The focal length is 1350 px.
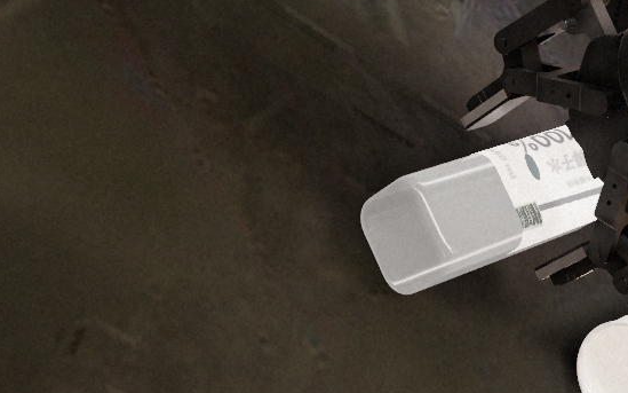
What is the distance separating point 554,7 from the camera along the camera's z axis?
63.3cm

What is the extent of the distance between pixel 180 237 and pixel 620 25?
1.193 ft

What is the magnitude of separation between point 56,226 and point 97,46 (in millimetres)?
97

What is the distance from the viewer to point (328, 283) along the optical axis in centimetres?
65.7

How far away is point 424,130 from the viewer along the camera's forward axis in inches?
28.66

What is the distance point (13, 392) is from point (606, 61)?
302mm

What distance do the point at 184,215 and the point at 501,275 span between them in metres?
0.185

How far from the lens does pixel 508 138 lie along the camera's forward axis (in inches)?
29.86

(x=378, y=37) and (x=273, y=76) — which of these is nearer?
(x=273, y=76)

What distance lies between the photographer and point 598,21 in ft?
2.051

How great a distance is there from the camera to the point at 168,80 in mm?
654

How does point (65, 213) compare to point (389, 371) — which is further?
point (389, 371)

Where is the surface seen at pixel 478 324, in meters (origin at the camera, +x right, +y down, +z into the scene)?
(0.085, 0.066, 0.696)

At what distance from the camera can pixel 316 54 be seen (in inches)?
27.89

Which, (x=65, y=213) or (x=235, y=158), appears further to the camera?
(x=235, y=158)

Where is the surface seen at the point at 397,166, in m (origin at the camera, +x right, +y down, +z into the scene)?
(0.044, -0.016, 0.708)

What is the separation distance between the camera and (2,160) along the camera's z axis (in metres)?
0.592
